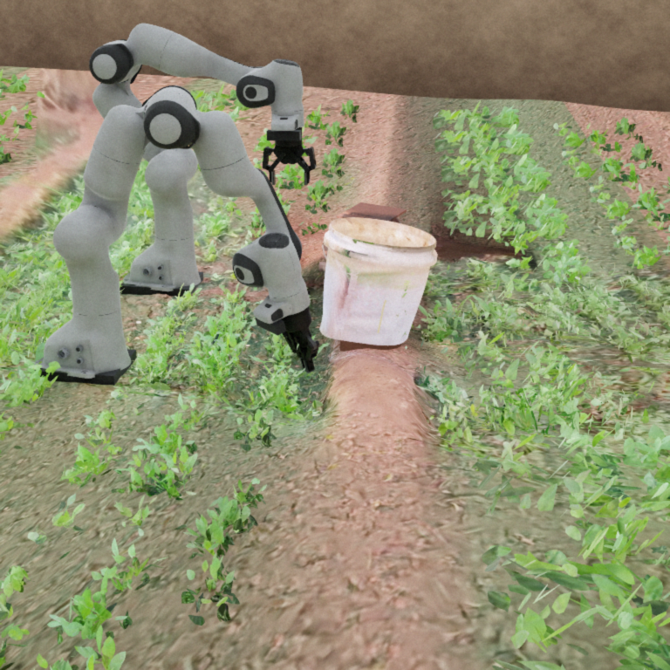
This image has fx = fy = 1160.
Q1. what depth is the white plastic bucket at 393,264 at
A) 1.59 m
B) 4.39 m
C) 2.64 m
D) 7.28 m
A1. C

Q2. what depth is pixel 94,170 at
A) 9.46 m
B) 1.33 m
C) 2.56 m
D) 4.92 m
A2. C

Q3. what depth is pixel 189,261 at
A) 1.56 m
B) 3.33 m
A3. B

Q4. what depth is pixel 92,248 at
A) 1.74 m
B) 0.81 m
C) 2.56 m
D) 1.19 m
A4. C

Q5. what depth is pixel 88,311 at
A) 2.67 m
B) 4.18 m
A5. A

